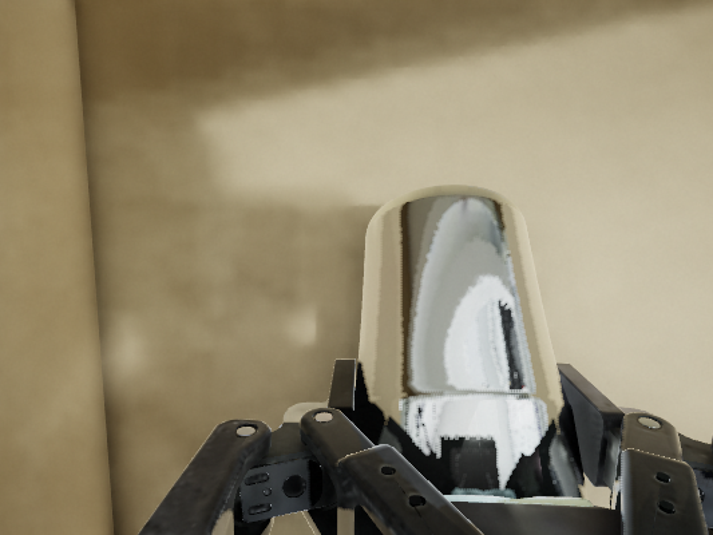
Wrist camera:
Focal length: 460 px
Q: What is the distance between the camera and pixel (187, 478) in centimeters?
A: Approximately 9.0 cm
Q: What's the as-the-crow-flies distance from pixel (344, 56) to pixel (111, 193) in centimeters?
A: Approximately 14.2 cm
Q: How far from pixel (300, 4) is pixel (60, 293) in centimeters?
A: Approximately 20.8 cm
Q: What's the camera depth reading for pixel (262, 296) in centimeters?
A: Approximately 19.7 cm
